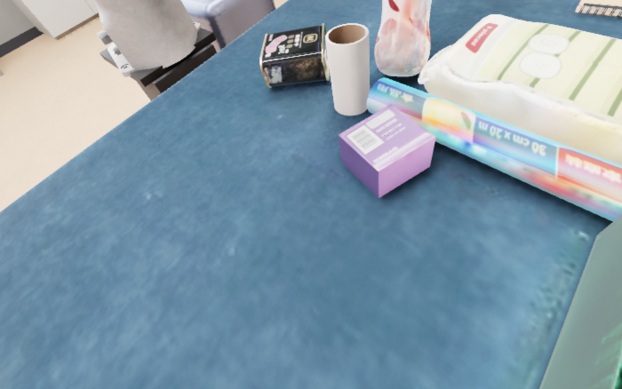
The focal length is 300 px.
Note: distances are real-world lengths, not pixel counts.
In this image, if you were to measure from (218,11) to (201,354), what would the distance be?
2.282 ft

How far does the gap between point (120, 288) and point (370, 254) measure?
260 mm

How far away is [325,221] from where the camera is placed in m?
0.309

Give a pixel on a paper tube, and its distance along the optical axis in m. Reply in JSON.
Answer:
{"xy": [349, 74], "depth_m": 0.342}

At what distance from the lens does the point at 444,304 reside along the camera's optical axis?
0.246 metres

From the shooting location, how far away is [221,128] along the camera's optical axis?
0.427 meters

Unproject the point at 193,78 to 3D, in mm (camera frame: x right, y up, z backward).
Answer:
(-208, 205, -520)

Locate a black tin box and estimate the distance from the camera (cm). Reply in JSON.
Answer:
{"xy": [282, 51], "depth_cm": 42.2}

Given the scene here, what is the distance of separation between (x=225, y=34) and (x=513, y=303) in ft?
2.464

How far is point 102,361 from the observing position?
0.880ft

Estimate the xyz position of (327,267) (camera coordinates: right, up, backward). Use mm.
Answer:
(15, -69, -281)

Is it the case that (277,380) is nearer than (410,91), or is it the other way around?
(277,380)

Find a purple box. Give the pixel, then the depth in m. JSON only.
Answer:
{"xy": [379, 150], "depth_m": 0.291}

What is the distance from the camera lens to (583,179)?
24.5 centimetres

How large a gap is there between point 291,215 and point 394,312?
0.453ft

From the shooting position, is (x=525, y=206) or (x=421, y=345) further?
(x=525, y=206)

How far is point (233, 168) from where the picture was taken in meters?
0.377

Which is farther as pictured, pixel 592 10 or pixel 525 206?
pixel 592 10

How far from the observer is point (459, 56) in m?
0.318

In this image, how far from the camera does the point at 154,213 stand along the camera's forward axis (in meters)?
0.358
